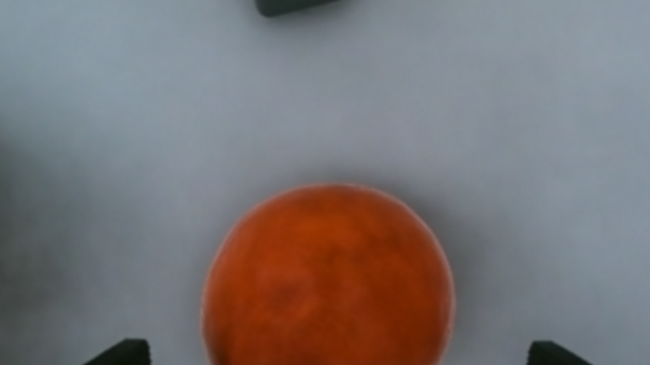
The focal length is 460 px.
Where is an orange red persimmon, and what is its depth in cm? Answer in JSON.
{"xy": [356, 315], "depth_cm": 11.1}
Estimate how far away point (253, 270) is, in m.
0.113
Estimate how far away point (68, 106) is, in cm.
16.2
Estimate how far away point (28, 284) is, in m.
0.165
